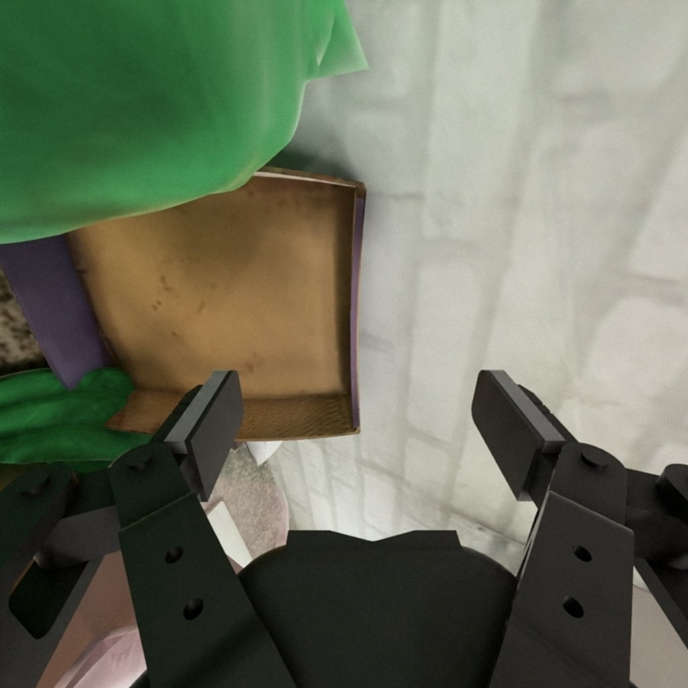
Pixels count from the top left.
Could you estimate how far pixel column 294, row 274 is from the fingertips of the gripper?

160mm.

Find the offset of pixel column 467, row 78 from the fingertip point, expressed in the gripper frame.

60mm to the right, 118mm up and 109mm forward.

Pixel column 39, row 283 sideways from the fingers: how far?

233mm to the left.

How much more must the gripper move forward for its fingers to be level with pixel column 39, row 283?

132mm.

